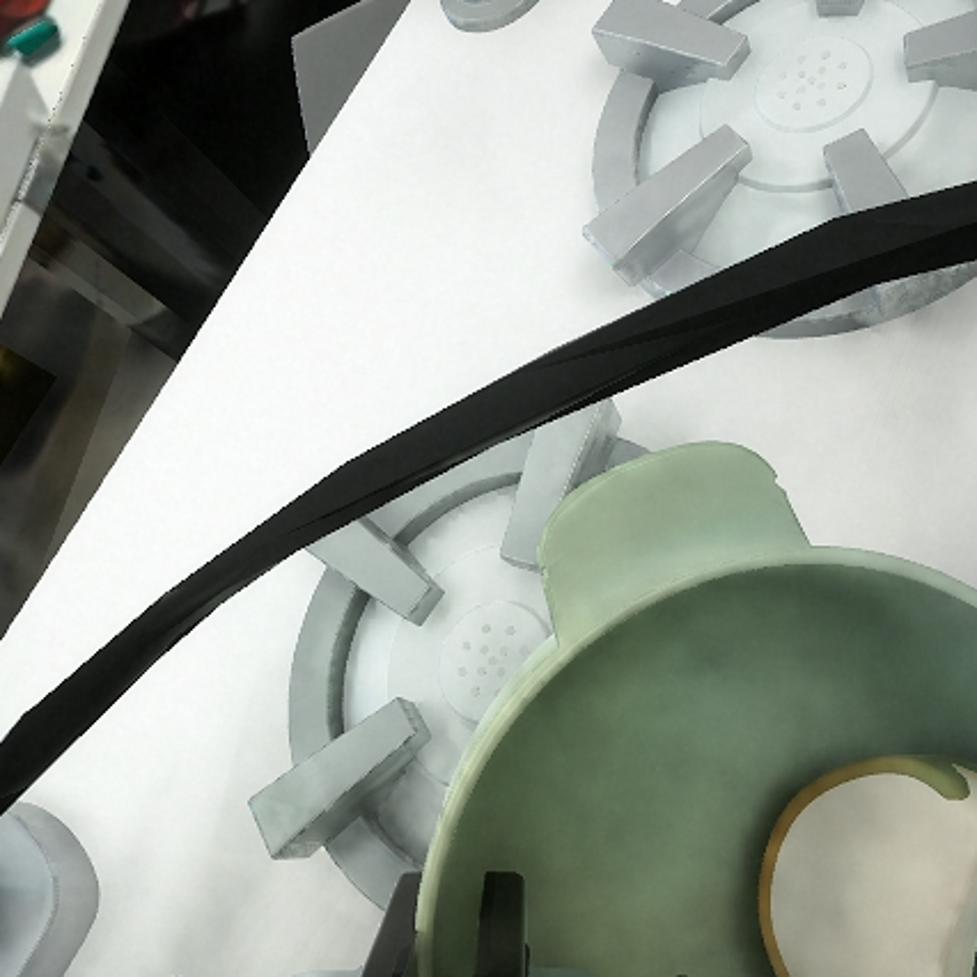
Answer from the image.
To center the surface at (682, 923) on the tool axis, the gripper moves 4.2 centimetres right and 1.7 centimetres down.
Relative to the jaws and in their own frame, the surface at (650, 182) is 4.2 centimetres right, 15.1 centimetres up and 11.2 centimetres forward.
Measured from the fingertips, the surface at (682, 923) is 5.8 centimetres away.
